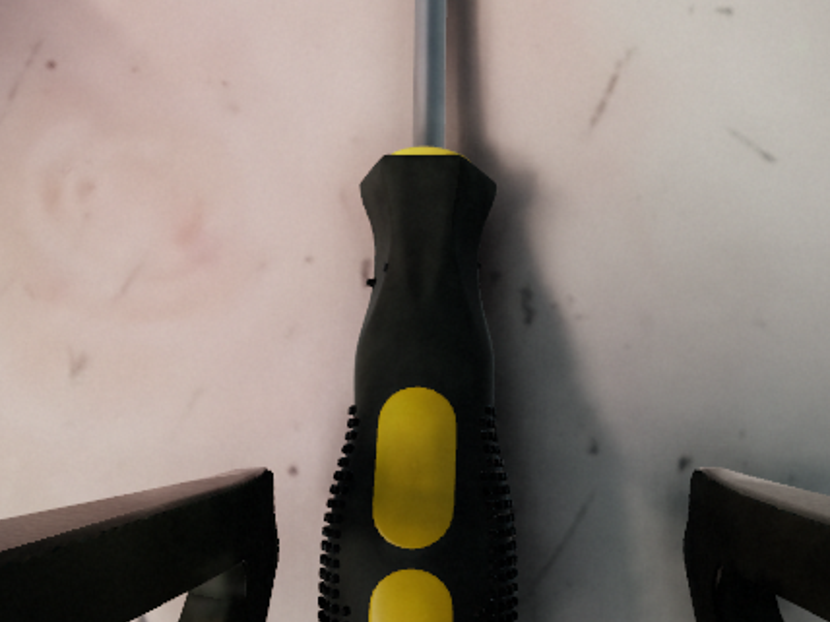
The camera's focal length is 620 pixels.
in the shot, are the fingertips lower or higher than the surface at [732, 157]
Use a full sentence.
In the shot, the fingertips appear lower than the surface at [732, 157].
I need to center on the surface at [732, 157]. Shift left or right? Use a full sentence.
Aligning the TCP with the surface at [732, 157] requires a shift to the right.
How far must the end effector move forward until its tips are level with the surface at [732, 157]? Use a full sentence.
In the pointing direction, the distance still to close between the jaws and the surface at [732, 157] is 3.5 cm.
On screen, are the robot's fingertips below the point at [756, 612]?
No.
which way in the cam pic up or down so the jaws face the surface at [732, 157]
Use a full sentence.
Per the wrist feed, pointing the jaws at the surface at [732, 157] needs a move up.
